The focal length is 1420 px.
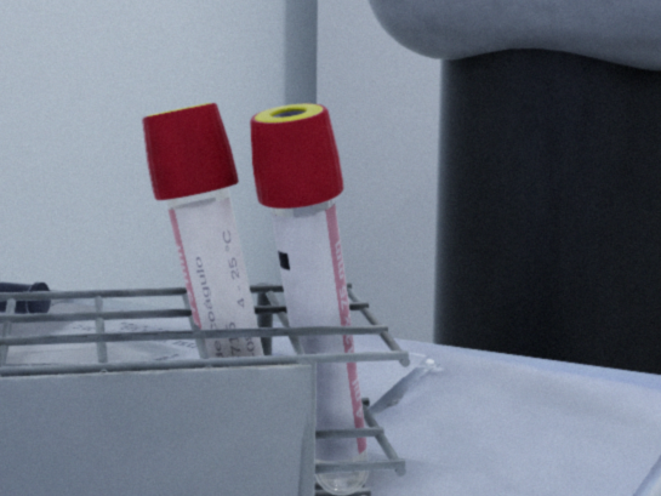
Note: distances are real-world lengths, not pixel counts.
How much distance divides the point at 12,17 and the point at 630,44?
1.417 m

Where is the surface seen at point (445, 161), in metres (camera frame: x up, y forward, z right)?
(0.040, 0.665, 0.054)

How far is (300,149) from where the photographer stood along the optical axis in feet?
0.856

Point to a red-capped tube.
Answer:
(200, 166)

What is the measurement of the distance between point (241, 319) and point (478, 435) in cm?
8.7

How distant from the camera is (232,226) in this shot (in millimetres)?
275

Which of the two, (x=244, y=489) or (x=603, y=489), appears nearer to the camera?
(x=244, y=489)

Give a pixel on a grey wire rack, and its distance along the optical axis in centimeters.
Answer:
(250, 485), 25.5 centimeters

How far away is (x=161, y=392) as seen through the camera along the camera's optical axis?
0.813 ft

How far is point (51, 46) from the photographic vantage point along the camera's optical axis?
1.963 meters

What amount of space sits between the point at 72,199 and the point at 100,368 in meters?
1.825

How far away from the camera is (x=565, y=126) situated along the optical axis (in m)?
0.615

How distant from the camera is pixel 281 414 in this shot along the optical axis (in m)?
0.253

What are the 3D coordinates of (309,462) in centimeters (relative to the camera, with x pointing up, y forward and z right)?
(-3.9, 25.5, -0.4)

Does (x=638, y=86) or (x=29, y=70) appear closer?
(x=638, y=86)

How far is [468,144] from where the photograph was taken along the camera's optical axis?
644 millimetres

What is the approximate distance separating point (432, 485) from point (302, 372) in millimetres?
67

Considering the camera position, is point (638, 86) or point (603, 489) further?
point (638, 86)

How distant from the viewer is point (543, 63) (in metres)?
0.612
